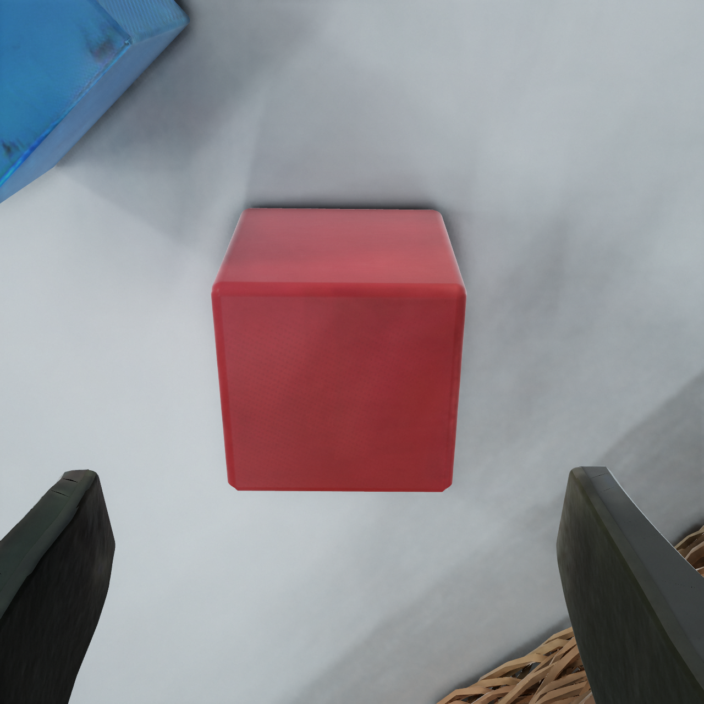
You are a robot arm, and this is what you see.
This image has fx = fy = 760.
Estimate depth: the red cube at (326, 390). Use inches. 6.1 inches
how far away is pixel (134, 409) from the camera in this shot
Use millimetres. 216 millimetres
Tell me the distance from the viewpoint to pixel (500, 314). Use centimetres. 20.2 centimetres
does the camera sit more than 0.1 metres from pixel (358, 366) yes
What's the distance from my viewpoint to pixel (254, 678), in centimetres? 26.6 centimetres
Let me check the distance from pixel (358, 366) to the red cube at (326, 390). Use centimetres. 0.9 centimetres
